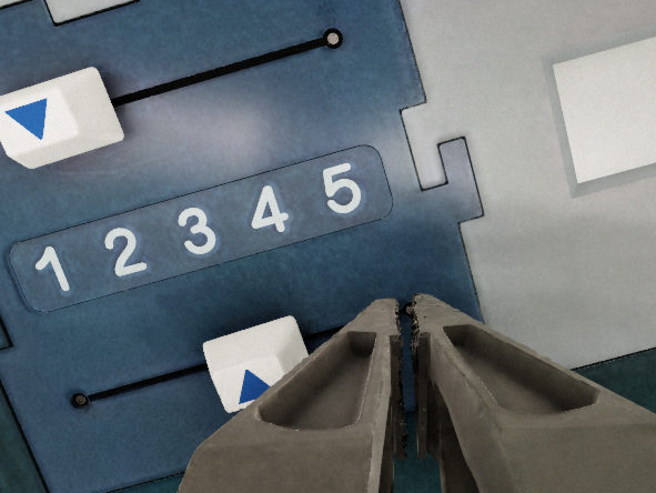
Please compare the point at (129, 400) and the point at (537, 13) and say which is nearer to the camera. the point at (537, 13)
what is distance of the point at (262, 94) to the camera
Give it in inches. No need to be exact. about 6 inches
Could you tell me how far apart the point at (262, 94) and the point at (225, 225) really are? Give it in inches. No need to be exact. about 1 inch
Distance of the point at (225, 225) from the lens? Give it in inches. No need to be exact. about 6 inches
